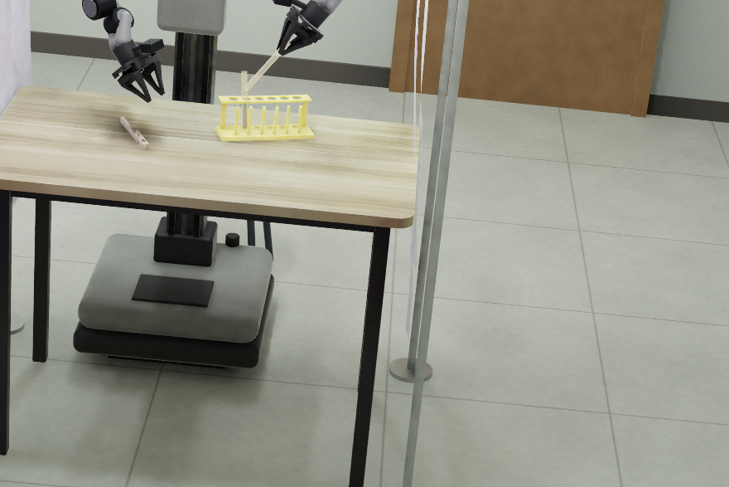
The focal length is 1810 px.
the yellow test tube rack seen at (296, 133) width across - 0.11 meters
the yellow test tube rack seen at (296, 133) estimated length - 0.22 meters
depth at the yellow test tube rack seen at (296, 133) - 4.42 meters
